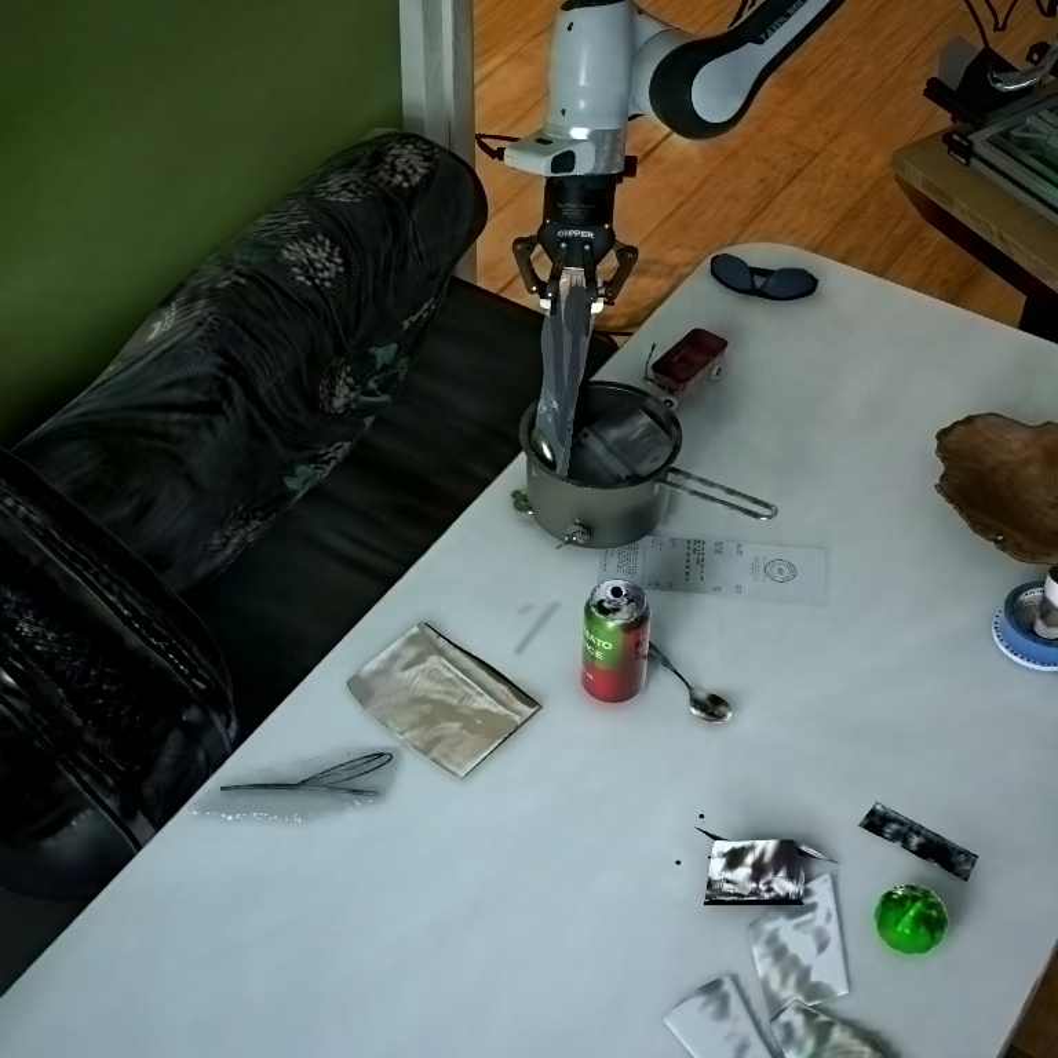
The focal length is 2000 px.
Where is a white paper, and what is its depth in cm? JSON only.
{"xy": [790, 573], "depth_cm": 213.4}
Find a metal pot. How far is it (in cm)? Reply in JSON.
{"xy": [604, 513], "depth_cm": 210.8}
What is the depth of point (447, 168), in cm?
264.6
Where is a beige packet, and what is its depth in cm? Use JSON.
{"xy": [453, 685], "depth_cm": 200.1}
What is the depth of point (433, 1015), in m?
1.745
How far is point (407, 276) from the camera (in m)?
2.673
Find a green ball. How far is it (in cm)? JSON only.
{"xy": [907, 908], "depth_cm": 177.0}
